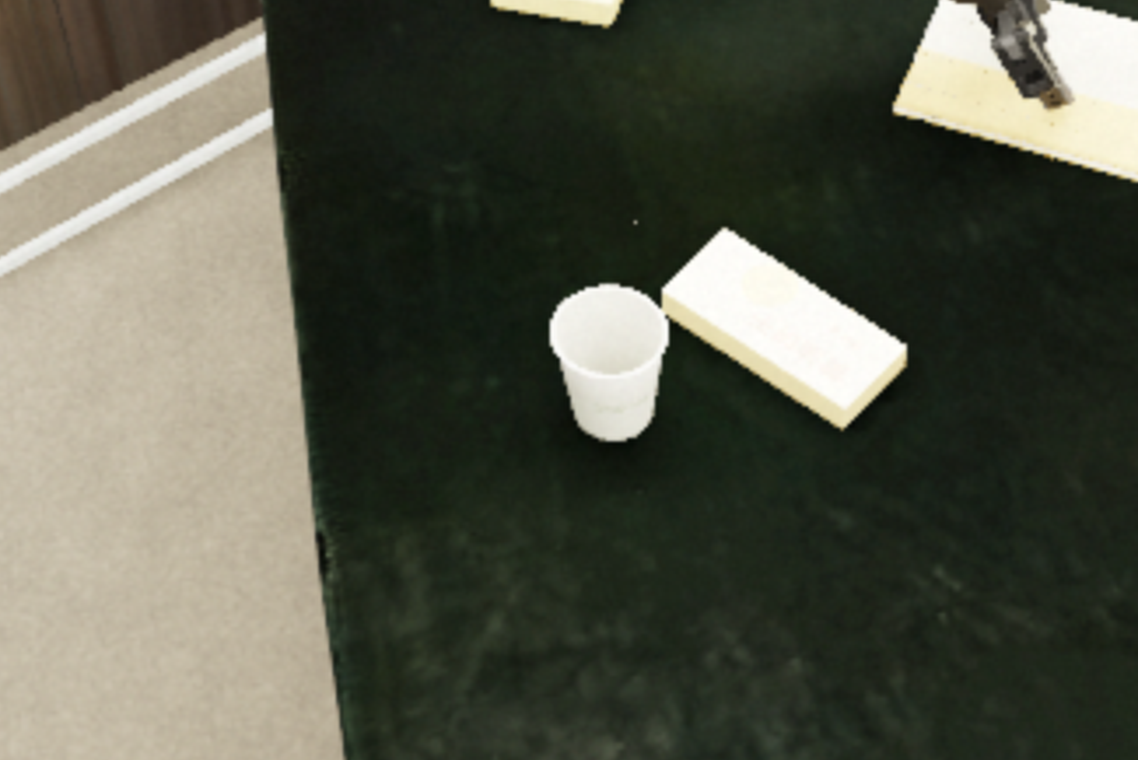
Lengthwise, the white cup comes in at around 0.10 m.
Edge to edge, the white cup spans 0.06 m.
The camera sees the white cup at a depth of 1.37 m.
